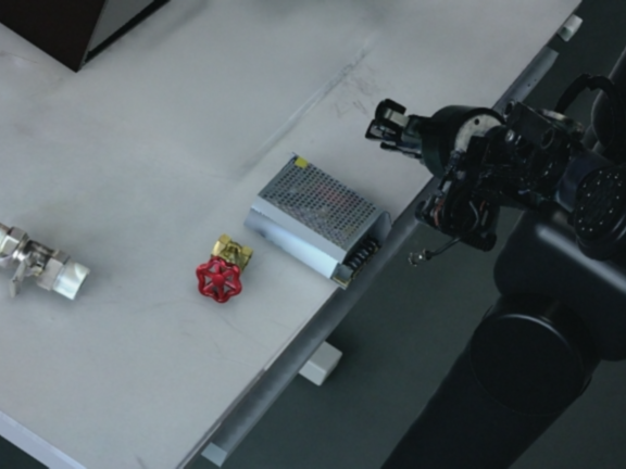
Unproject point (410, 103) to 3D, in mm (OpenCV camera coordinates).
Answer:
(109, -146, 2497)

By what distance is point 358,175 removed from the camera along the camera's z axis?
2363mm

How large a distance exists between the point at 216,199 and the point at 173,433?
1.115ft

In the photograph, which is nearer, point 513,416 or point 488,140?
point 488,140

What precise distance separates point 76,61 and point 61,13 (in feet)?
0.173

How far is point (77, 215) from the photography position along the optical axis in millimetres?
2147

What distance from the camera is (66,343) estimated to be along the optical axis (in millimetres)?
2013

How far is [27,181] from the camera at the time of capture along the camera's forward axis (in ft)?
7.073

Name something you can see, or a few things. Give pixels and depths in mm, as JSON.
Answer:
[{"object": "brass valve", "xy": [238, 258], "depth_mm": 2154}, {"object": "silver metal valve", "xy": [55, 262], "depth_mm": 2029}, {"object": "silver metal power supply", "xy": [354, 223], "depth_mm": 2229}]

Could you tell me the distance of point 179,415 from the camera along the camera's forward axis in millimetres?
2000

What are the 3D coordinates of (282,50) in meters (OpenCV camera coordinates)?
(-0.034, -0.204, 2.479)

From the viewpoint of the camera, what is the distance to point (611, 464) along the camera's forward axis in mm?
3356

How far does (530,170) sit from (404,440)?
0.533 meters

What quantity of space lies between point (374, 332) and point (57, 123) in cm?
121.6

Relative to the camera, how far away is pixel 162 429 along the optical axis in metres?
1.979

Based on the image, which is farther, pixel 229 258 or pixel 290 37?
pixel 290 37

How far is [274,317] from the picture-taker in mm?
2146

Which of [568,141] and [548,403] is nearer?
[568,141]
